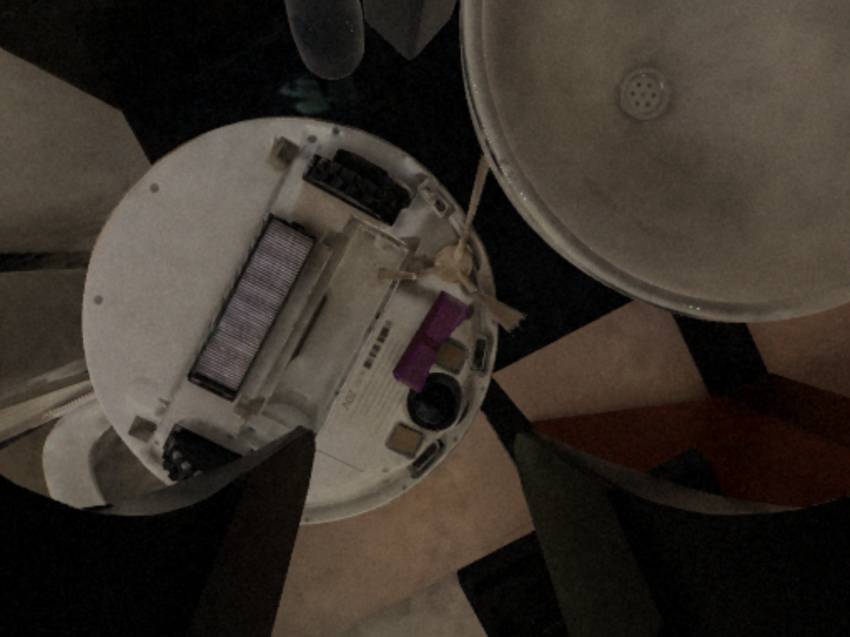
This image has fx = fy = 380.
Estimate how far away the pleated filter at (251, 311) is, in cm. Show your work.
True size ≈ 15.2 cm
Endpoints: (210, 392), (296, 223)
Size in the image = √((296 − 210)² + (392 − 223)²) = 190 px
Depth = focal length × true size ÷ size in the image = 380 × 15.2 ÷ 190 = 30.4 cm
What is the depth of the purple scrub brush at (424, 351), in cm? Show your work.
True size ≈ 7.7 cm
Endpoints: (404, 385), (457, 297)
Size in the image = √((457 − 404)² + (385 − 297)²) = 103 px
Depth = focal length × true size ÷ size in the image = 380 × 7.7 ÷ 103 = 28.4 cm
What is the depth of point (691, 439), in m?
1.046
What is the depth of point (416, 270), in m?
0.325
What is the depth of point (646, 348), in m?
1.262
